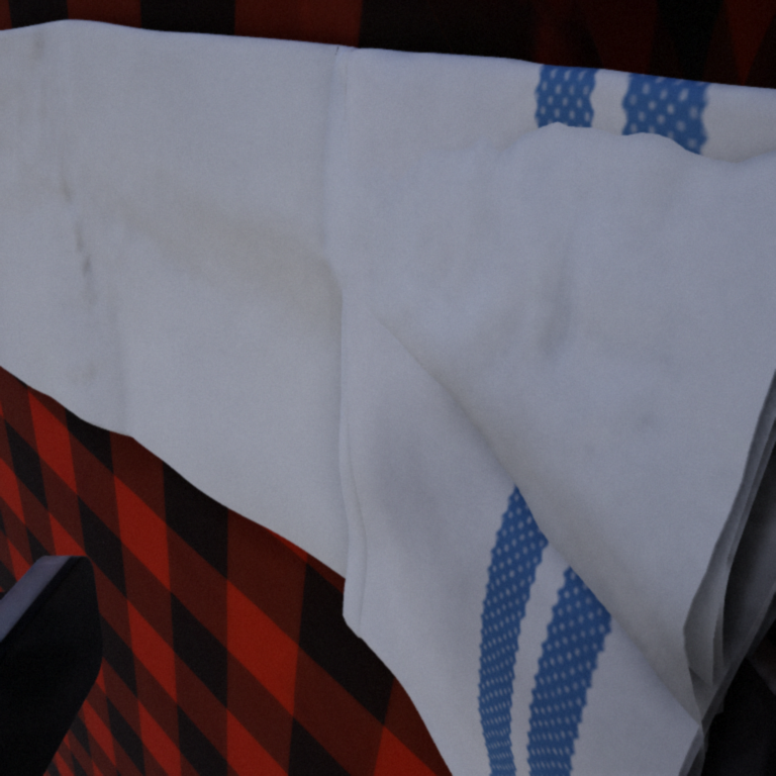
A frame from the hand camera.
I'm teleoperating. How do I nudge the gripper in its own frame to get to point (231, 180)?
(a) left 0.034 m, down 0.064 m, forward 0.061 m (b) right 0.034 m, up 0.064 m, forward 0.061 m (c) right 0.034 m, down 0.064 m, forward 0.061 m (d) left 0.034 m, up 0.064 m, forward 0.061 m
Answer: d
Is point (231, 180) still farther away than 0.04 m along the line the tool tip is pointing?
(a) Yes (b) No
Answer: a
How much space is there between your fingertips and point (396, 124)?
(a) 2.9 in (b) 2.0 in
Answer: a
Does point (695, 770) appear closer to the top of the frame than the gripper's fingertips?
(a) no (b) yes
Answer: a
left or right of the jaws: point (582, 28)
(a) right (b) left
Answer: a
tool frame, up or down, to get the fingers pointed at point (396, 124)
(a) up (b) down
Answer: a
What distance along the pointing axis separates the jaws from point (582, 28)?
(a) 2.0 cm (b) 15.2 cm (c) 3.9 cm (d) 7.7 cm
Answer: a
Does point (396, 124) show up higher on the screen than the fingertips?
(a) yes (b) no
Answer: a
